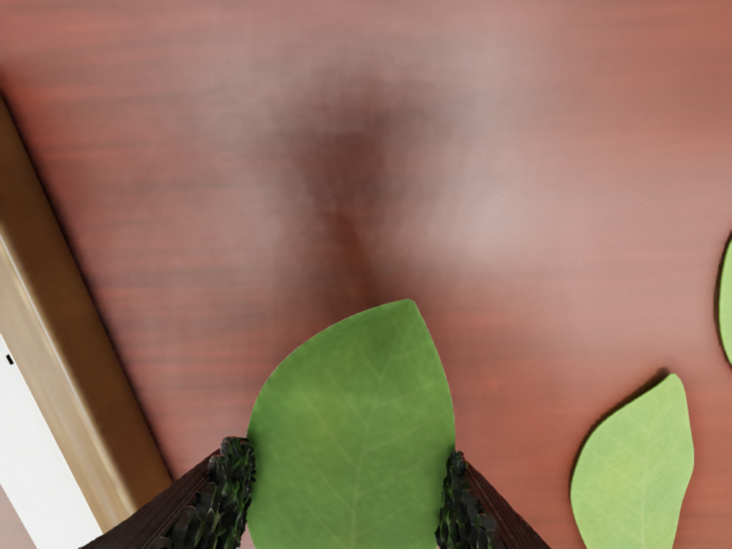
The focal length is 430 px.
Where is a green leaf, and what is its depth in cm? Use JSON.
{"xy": [639, 493], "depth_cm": 16.1}
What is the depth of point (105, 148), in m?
0.131
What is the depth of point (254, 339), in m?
0.147
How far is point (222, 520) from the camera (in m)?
0.078
